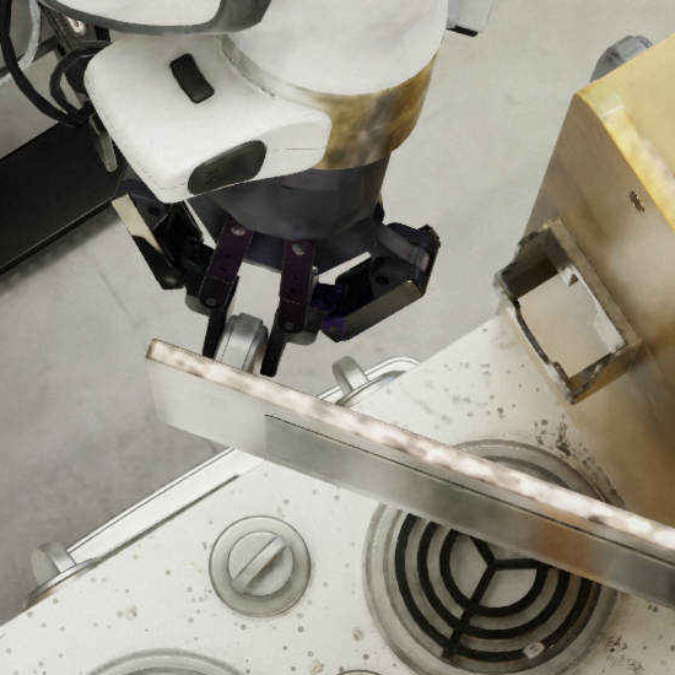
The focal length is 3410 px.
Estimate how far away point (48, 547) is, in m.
1.823
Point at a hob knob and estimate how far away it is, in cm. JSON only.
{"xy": [264, 559], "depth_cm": 175.8}
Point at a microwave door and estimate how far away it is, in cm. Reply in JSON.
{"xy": [360, 464], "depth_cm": 144.2}
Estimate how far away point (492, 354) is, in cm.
179.4
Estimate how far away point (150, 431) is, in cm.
236.6
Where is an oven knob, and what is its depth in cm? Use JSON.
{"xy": [52, 561], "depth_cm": 181.6}
